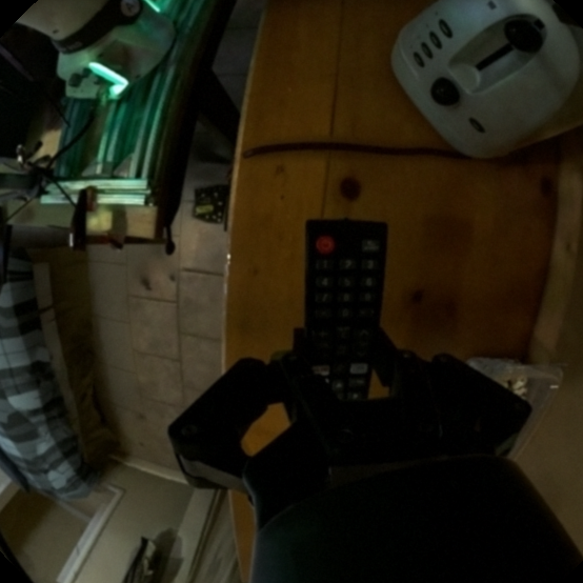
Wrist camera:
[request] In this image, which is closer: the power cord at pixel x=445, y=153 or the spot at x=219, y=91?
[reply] the power cord at pixel x=445, y=153
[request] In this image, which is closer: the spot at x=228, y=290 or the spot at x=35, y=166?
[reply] the spot at x=228, y=290
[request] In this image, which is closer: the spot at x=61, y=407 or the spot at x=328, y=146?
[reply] the spot at x=328, y=146
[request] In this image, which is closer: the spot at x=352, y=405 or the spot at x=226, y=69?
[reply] the spot at x=352, y=405
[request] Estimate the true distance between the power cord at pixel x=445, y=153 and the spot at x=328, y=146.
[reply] about 115 mm
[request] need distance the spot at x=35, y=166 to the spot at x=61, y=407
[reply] about 1314 mm
